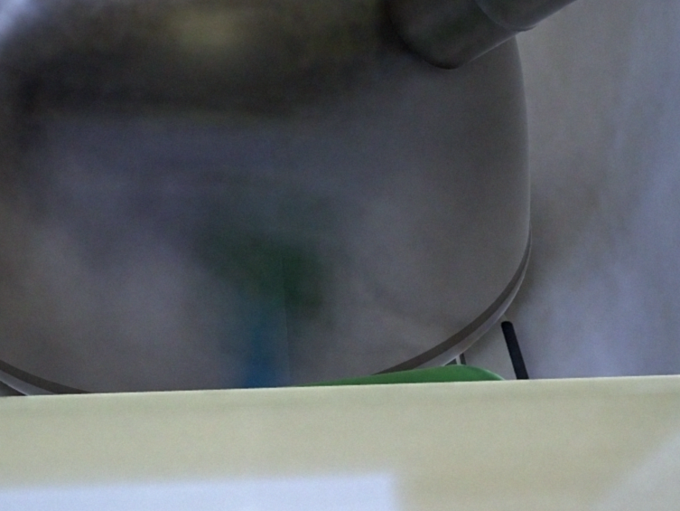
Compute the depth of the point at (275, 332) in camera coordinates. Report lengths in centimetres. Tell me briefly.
The distance between the lens and the point at (275, 332) is 45.4 cm.
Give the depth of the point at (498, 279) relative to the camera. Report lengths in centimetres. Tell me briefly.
The camera is separated from the point at (498, 279) by 49.9 cm.
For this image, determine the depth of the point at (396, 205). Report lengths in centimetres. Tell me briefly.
The distance from the camera to the point at (396, 205) is 45.2 cm.
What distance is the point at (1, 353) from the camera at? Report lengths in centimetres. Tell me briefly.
The z-distance from the camera to the point at (1, 353) is 48.1 cm.
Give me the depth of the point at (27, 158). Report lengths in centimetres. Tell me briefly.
The camera is separated from the point at (27, 158) by 44.4 cm.
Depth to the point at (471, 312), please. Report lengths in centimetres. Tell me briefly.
Relative to the camera, the point at (471, 312) sits at a depth of 49.0 cm.
